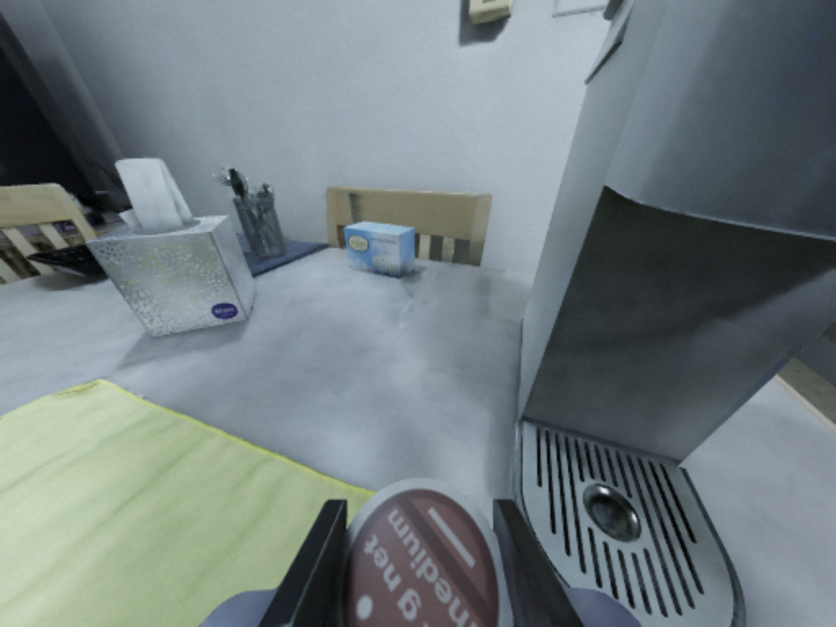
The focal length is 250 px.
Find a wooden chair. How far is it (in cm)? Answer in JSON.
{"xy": [430, 209], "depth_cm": 58.8}
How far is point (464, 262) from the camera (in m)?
0.69
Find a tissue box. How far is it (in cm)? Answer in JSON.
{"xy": [165, 281], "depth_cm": 31.0}
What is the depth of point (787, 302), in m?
0.11
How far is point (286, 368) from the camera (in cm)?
28.8
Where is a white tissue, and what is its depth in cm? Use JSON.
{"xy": [164, 208], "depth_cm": 31.1}
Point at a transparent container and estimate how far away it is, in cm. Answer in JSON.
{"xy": [262, 232], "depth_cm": 54.9}
